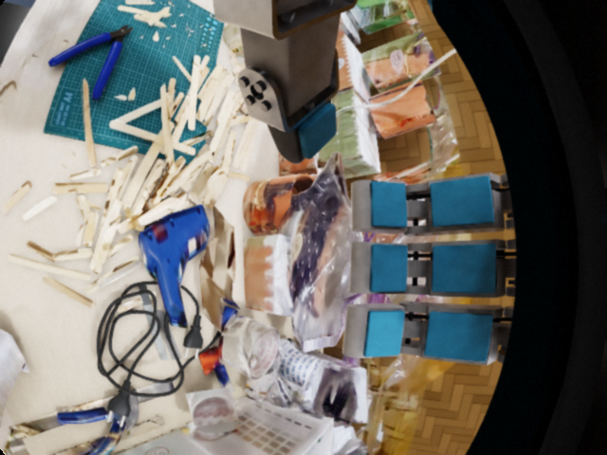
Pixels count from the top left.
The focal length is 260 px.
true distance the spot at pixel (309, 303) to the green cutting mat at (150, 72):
0.391 metres
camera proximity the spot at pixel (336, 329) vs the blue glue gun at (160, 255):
The blue glue gun at (160, 255)
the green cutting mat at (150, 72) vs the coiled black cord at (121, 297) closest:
The coiled black cord
